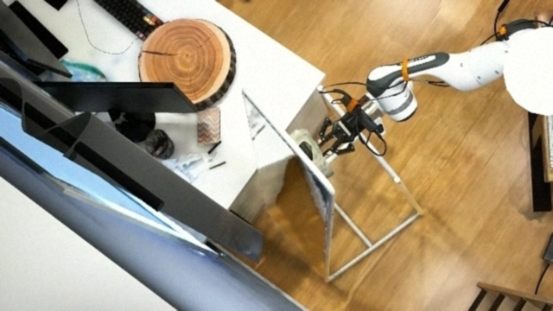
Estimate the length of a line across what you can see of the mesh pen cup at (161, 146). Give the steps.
Actual span ≈ 11.9 cm
Edge pixels: (148, 133), (171, 156)
Apparent span = √((171 − 148)² + (156 − 133)²) = 33 px
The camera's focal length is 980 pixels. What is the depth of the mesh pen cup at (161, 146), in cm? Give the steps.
Depth = focal length × actual span ÷ apparent span = 980 × 11.9 ÷ 33 = 353.4 cm
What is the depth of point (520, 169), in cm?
410.5
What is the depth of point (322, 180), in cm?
260.4
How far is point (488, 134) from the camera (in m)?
4.16
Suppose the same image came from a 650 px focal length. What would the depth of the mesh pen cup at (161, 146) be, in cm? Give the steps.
Depth = focal length × actual span ÷ apparent span = 650 × 11.9 ÷ 33 = 234.4 cm
